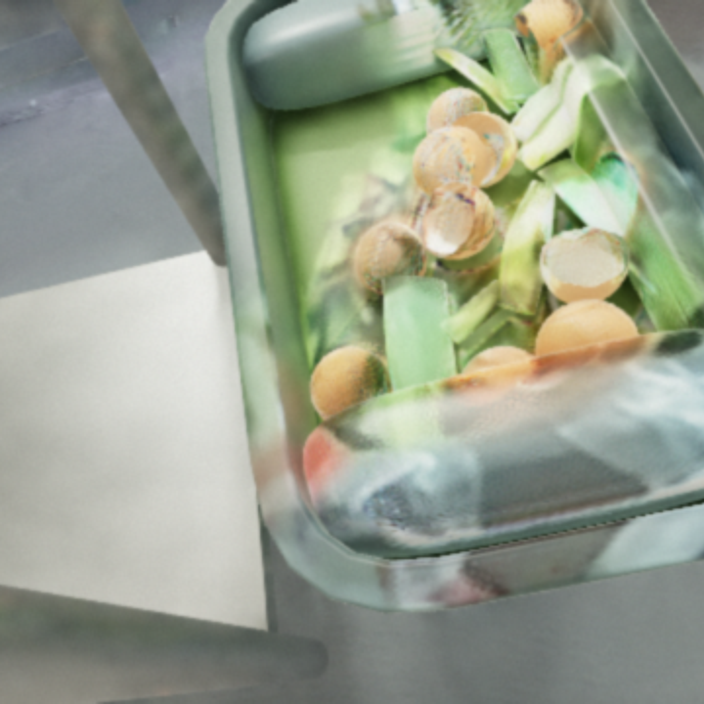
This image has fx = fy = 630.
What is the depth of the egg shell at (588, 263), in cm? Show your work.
Real span ~ 4.4 cm
Edges: (539, 267), (629, 261)
Span in the image = sqrt((629 - 539)**2 + (267 - 261)**2) = 90 px
Distance from the camera = focal length * real span / span in the image = 630 * 4.4 / 90 = 30.8 cm
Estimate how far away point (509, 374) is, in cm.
26.4
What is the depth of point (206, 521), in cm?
52.8
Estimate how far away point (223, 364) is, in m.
0.591
